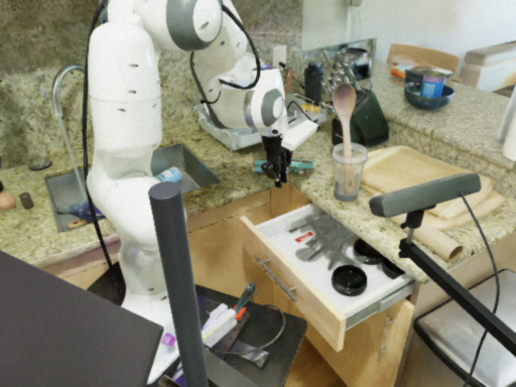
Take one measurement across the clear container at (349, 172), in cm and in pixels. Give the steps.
Actual size ≈ 8.1 cm
Opposite edges: (333, 172), (362, 172)
Size in the image = 362 - 333 = 29 px
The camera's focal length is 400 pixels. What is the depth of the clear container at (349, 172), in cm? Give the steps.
Distance from the camera = focal length × actual size / size in the image = 400 × 8.1 / 29 = 111.7 cm
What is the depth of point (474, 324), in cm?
106.4
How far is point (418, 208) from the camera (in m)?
0.551
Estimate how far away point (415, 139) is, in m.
1.443
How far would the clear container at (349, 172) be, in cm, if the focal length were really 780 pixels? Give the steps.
Distance from the camera = focal length × actual size / size in the image = 780 × 8.1 / 29 = 217.9 cm
